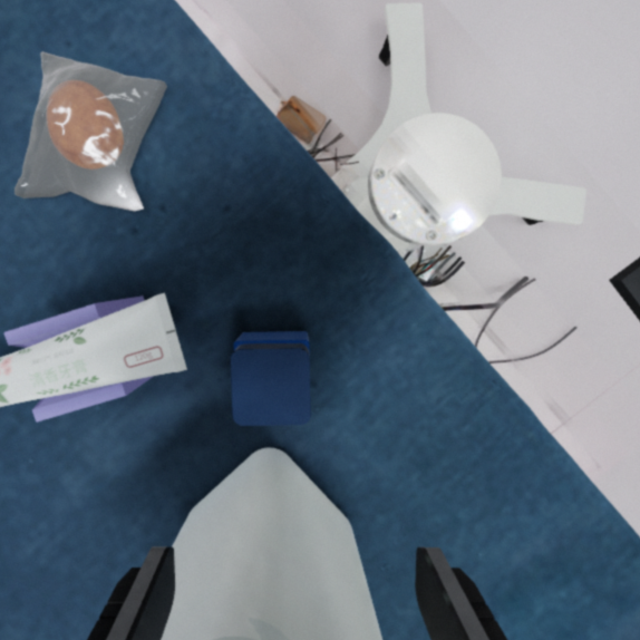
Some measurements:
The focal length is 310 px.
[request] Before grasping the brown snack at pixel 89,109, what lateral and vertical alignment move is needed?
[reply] left: 16.5 centimeters, then up: 23.3 centimeters
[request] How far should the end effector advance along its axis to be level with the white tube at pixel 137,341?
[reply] approximately 11.0 centimeters
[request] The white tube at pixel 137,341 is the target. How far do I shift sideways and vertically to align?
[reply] left: 10.9 centimeters, then up: 5.2 centimeters
